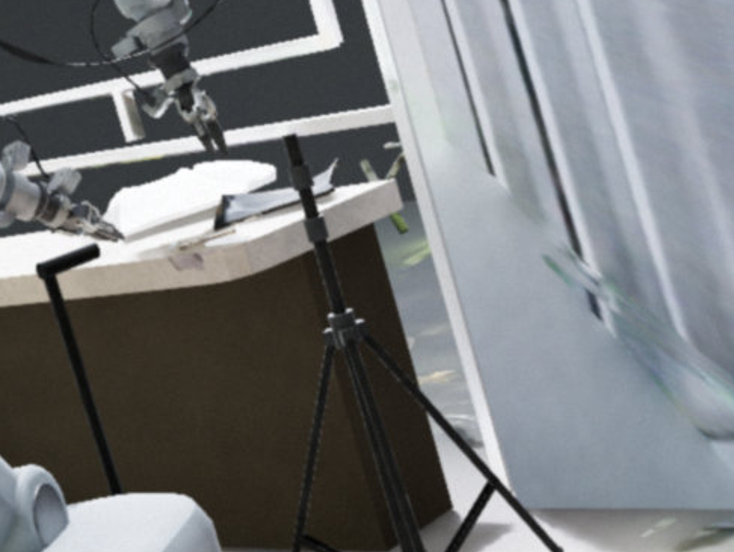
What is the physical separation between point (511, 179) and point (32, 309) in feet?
3.384

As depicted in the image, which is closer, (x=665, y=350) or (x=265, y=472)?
(x=665, y=350)

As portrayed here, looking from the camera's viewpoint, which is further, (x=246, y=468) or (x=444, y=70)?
(x=246, y=468)

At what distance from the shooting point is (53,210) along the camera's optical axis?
3.057m

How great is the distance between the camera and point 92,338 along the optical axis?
10.996 ft

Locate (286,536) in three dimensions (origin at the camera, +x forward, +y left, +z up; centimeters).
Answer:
(318.5, 13.7, -44.0)

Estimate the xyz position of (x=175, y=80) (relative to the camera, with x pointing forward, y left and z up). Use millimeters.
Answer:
(3019, 308, 314)

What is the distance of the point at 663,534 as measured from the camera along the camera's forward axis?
2.774 meters

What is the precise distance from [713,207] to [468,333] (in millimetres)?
588

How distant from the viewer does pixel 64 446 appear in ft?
11.515

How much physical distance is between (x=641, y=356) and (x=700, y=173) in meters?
0.318

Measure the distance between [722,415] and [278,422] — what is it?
0.754 meters

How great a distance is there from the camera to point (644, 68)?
2.654 metres

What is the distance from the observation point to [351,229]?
2.973m

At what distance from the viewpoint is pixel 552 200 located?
2.831m

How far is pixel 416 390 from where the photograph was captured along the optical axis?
8.766ft
